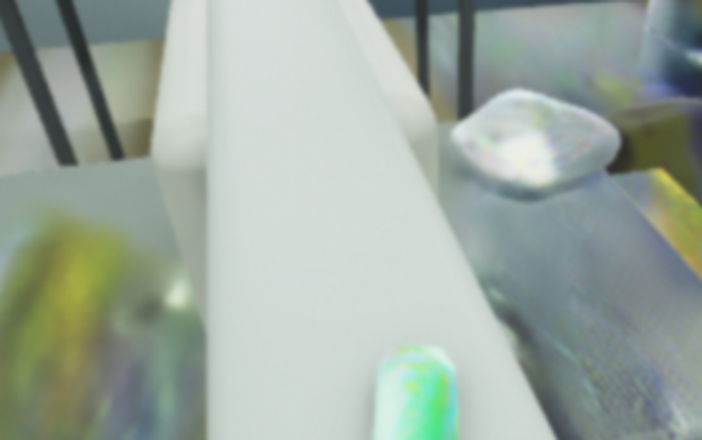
Q: Which one is deeper in the image, point (549, 179) or point (305, 59)?
A: point (549, 179)
Q: What's the as-the-crow-flies distance from point (690, 157) to point (305, 59), in centimeters?
A: 132.2 centimetres
Q: camera to point (509, 99) distance pls
I need it in centimeters.
A: 68.7 centimetres
Q: Depth of point (388, 225) from the viewer, in centimeters?
A: 25.3 centimetres
Q: Distance of point (122, 277) from the lens, in centimeters?
A: 57.3 centimetres
Q: For my depth test, please say which of point (690, 157) and point (481, 373) is the farther object.
A: point (690, 157)
Q: What is the true 3D distance from point (388, 225) to point (122, 277), in centimeters?
A: 37.6 centimetres
